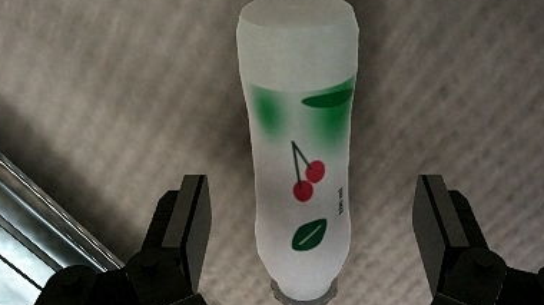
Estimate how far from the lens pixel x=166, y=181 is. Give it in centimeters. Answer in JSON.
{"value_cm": 21.3}

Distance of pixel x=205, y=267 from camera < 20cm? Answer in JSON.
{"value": false}

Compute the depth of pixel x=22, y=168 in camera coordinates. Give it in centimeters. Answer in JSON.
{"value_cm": 21.2}

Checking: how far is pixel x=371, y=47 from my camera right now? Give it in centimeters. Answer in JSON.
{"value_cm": 18.0}

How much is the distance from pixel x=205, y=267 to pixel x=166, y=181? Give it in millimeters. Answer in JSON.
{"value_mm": 47}

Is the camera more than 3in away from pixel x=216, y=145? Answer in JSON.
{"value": true}

